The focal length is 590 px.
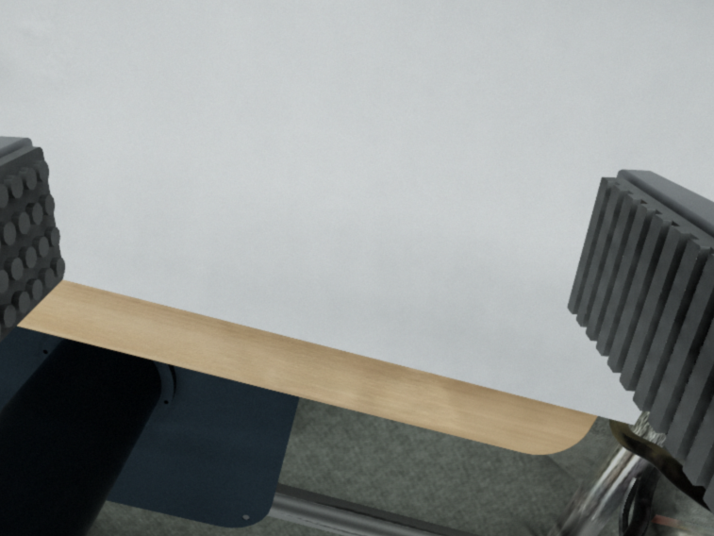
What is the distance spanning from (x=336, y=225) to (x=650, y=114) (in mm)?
119

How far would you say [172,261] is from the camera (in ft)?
0.82

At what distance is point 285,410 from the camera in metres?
0.81

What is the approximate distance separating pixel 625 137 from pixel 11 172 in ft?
0.67

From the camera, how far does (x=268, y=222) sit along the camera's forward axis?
0.24 m

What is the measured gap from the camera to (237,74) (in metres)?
0.22

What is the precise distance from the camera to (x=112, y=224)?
0.24 m

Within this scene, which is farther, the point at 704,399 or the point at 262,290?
the point at 262,290

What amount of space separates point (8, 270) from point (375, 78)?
0.534 ft

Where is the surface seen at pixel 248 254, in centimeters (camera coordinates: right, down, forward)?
(-4.6, -0.6, 24.8)

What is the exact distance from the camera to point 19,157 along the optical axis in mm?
80

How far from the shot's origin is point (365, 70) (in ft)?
0.70

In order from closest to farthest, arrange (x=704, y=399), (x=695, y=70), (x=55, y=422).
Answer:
(x=704, y=399) < (x=695, y=70) < (x=55, y=422)

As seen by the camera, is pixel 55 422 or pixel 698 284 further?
pixel 55 422

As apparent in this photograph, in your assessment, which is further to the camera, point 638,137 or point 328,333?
point 328,333

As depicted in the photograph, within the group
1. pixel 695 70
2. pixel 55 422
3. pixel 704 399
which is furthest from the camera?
pixel 55 422

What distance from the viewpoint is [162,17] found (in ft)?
0.69

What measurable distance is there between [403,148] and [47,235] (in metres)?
0.16

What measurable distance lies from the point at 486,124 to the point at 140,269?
154 mm

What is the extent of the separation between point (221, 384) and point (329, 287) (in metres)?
0.59

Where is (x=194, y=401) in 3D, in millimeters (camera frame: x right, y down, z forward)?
(-229, 189, 815)

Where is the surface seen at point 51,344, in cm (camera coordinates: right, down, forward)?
(-41.1, 10.3, 76.9)

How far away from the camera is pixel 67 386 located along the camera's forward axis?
0.65 metres
